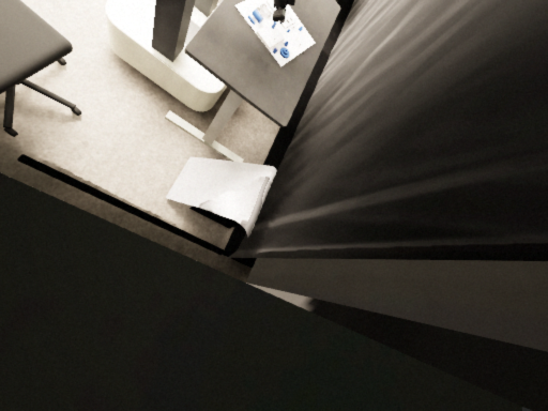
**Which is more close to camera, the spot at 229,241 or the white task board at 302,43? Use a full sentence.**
Checking the spot at 229,241 against the white task board at 302,43, the one with less depth is the white task board at 302,43.

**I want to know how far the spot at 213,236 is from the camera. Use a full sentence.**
The distance between the lens and the spot at 213,236 is 6.0 ft.

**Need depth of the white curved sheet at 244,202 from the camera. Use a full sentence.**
The white curved sheet at 244,202 sits 4.8 ft from the camera.

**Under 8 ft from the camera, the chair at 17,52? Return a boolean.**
True

